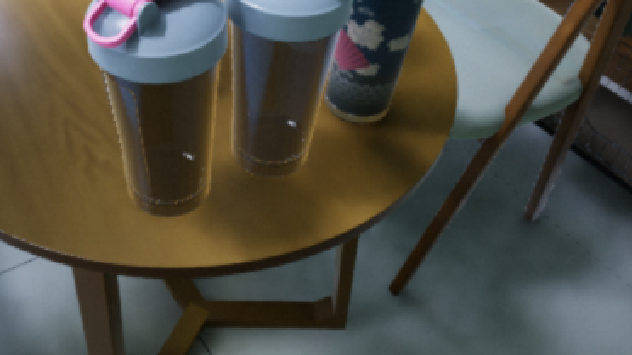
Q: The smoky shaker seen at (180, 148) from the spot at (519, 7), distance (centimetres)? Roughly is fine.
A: 85 centimetres.
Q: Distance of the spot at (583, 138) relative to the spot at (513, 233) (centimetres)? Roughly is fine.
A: 27 centimetres.
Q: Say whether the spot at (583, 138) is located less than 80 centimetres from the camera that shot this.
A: No.
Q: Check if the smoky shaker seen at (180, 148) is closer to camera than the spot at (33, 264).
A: Yes.
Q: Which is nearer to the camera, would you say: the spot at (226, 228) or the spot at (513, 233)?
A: The spot at (226, 228).
